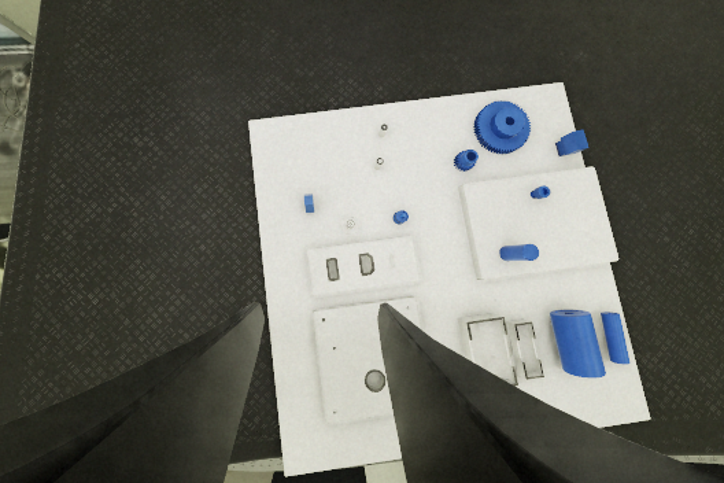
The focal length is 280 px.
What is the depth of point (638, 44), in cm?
35.1
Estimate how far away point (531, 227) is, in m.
0.300
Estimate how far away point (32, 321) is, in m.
0.302
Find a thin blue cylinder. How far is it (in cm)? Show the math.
Location: (616, 354)
Endpoints: (609, 311), (620, 363)
Size in the image = √((620 − 609)² + (363 − 311)²) = 53 px
True size ≈ 5.2 cm
Distance from the camera = focal length × true size ÷ size in the image = 280 × 5.2 ÷ 53 = 27.5 cm
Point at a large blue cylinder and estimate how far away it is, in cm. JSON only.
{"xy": [588, 362], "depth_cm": 26.5}
